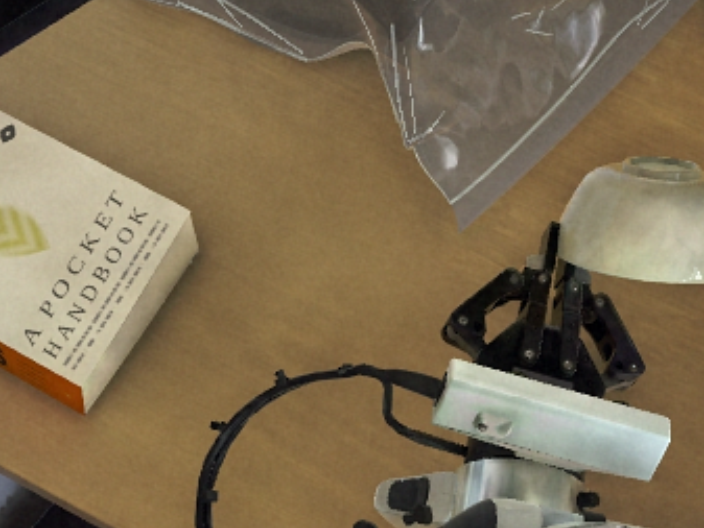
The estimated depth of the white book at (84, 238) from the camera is 1.4 m.
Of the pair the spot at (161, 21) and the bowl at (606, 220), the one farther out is the spot at (161, 21).
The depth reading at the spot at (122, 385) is 1.4 m.
